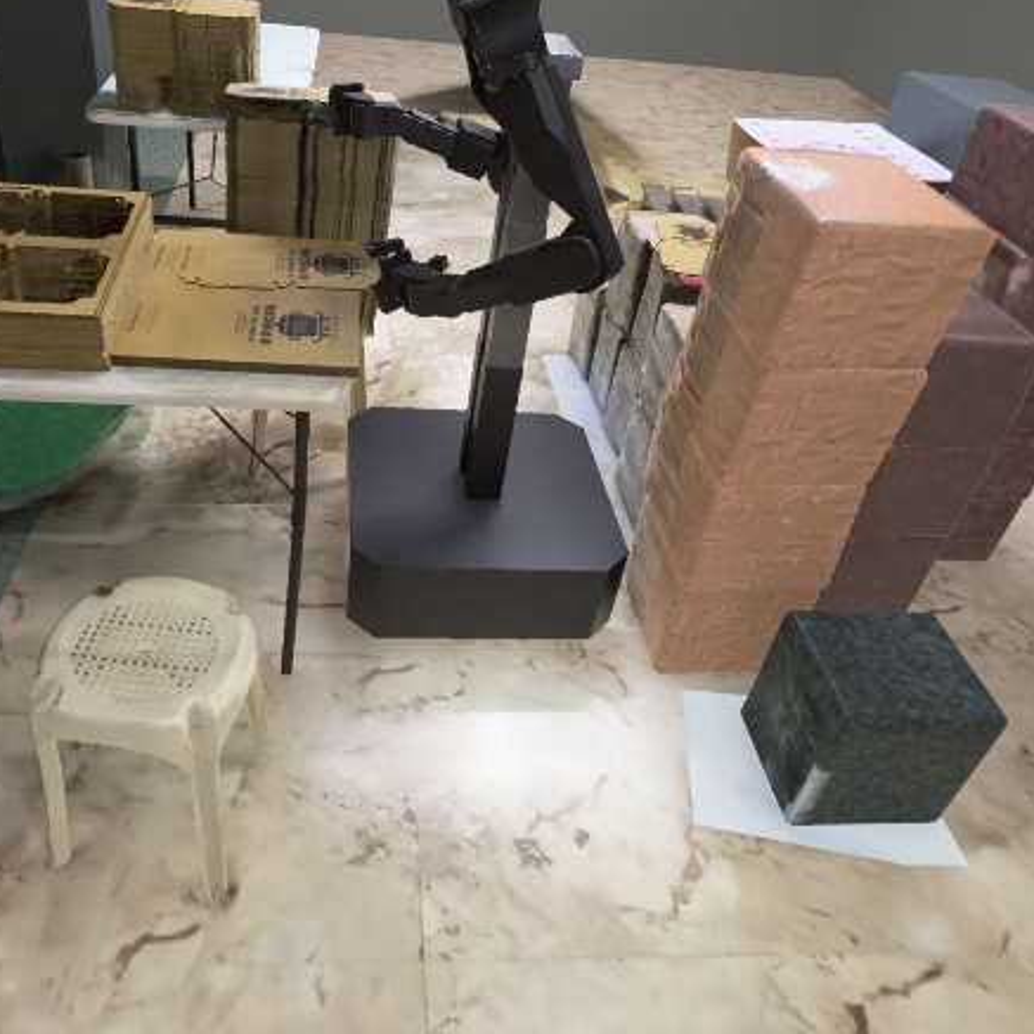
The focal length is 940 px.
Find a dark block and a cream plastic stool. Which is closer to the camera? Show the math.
Dark block: at (876, 734), depth: about 164.8 cm
Cream plastic stool: at (145, 682), depth: about 139.9 cm
Compare the depths: 139.9 < 164.8
Closer to the camera: cream plastic stool
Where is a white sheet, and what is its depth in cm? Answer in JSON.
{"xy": [739, 803], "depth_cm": 184.4}
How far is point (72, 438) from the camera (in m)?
2.295
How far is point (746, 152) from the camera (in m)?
1.716
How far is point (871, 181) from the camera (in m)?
1.634
